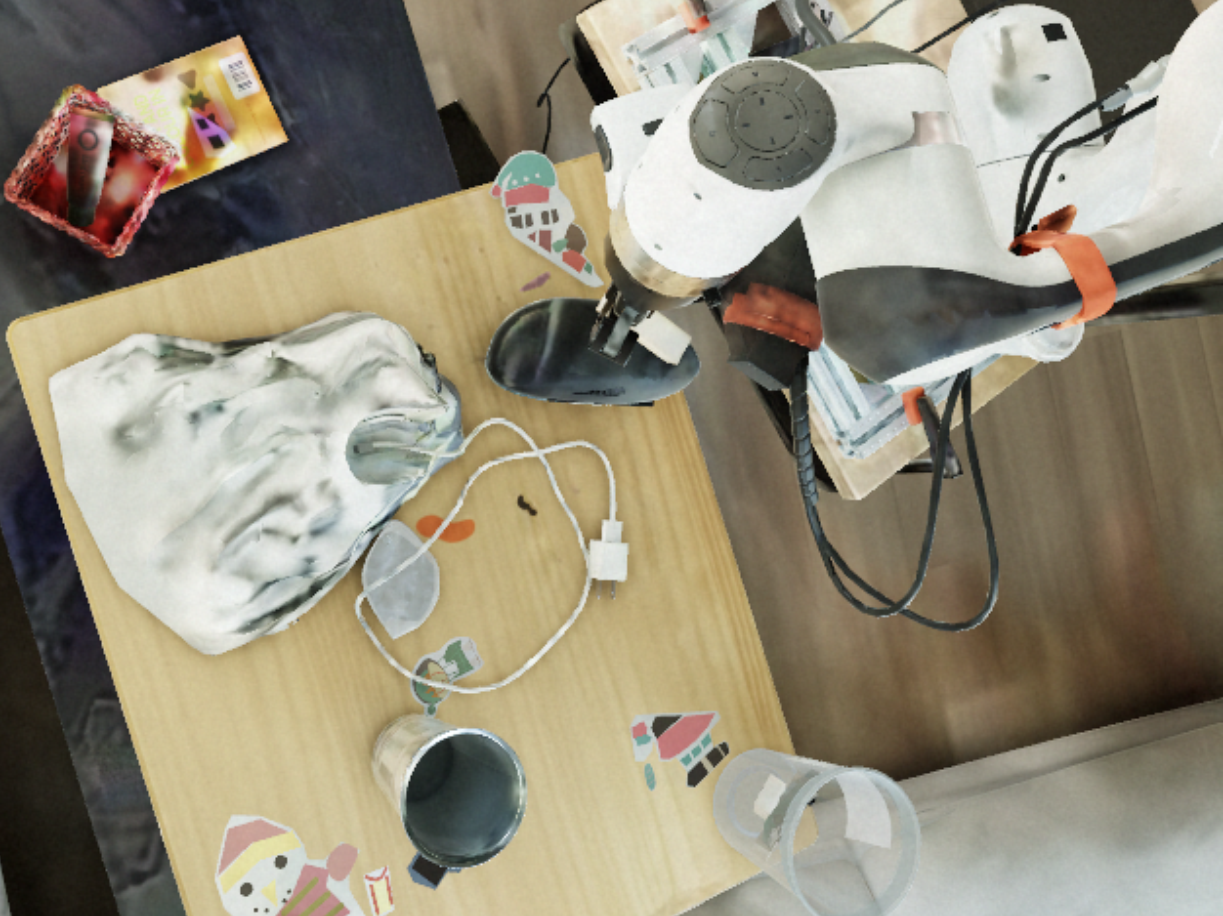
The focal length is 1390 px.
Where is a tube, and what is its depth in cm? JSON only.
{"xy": [88, 124], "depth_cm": 146.6}
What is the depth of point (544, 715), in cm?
109.5
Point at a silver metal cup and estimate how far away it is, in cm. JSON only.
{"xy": [462, 809], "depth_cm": 101.3}
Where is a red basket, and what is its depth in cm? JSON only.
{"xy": [122, 204], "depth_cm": 154.6}
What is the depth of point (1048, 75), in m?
1.119
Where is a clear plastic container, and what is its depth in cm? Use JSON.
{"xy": [757, 805], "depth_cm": 106.6}
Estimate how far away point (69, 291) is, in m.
1.528
